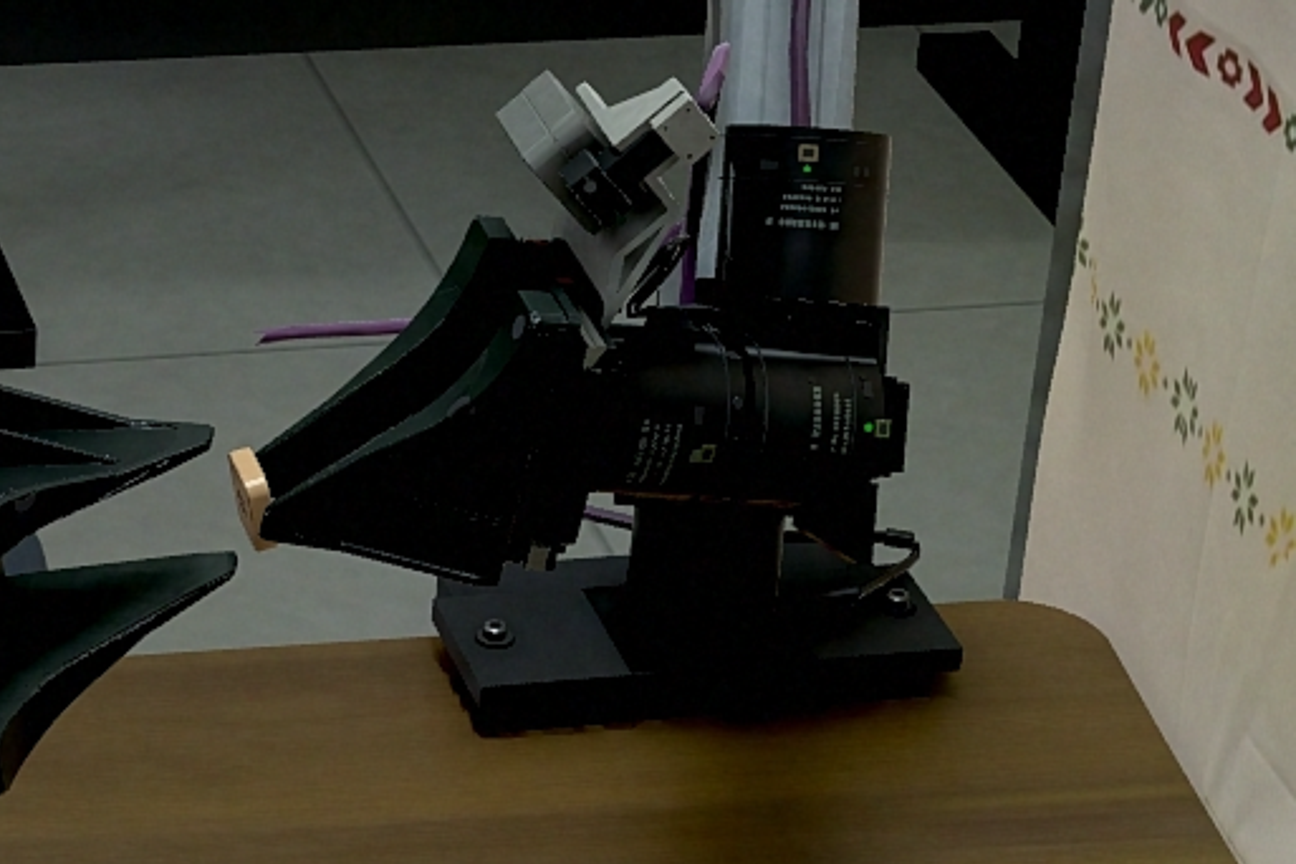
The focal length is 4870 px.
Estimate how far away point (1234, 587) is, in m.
1.940
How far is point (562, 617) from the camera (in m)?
2.013
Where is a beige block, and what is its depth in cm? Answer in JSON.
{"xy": [246, 493], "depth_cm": 159.8}
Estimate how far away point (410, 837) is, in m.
1.904
